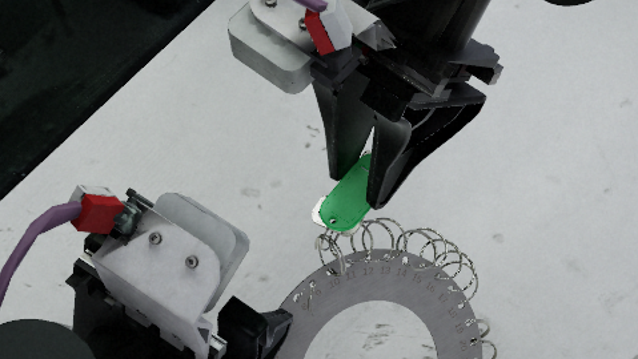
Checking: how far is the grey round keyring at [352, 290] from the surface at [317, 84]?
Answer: About 0.4ft.
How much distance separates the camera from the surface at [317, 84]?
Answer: 4.1ft or so.
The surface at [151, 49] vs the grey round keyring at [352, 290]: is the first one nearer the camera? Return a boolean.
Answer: False
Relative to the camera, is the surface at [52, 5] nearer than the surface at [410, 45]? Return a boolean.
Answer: False
